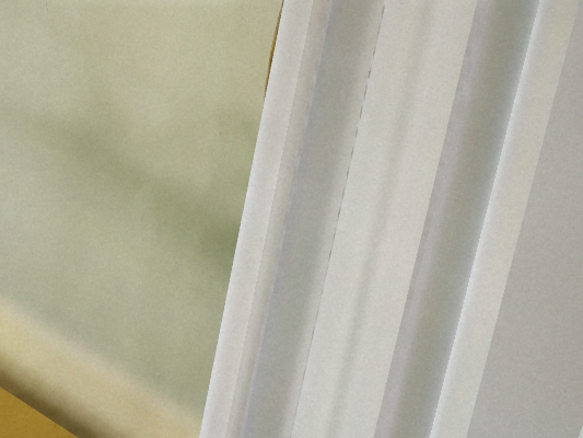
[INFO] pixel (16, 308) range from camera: 49.6 cm
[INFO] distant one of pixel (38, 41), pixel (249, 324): pixel (38, 41)
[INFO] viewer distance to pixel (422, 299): 34.1 cm
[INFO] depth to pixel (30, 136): 47.9 cm
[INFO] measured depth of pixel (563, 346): 35.5 cm
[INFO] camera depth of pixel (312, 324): 35.4 cm
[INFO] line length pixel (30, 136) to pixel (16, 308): 4.4 cm
